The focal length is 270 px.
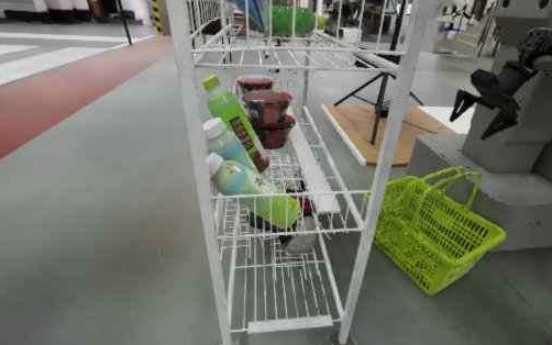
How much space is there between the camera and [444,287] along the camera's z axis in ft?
2.602

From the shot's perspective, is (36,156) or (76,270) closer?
(76,270)

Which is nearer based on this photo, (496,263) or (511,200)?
(511,200)

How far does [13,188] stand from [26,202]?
15.0 centimetres

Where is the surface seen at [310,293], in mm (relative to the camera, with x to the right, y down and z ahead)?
(103, 344, 783)

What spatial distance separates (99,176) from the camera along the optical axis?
50.95 inches

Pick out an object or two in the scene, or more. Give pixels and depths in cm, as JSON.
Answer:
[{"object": "lime green basket", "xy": [446, 273], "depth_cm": 68.7}, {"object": "black tripod stand", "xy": [381, 102], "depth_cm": 168.1}]

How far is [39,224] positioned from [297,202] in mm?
1033

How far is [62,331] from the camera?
2.336ft

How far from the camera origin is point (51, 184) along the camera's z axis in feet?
4.067

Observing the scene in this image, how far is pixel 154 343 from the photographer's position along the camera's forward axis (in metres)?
0.682

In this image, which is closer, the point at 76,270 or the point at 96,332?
the point at 96,332

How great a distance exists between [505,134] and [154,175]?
137.5 centimetres

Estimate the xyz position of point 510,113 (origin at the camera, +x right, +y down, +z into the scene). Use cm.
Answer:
(51.3, -12.8, 55.4)

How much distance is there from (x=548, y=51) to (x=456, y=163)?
1.503 ft

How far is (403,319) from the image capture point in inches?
28.15

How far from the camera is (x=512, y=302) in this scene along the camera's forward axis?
29.41 inches

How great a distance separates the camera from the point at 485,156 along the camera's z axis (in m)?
0.890
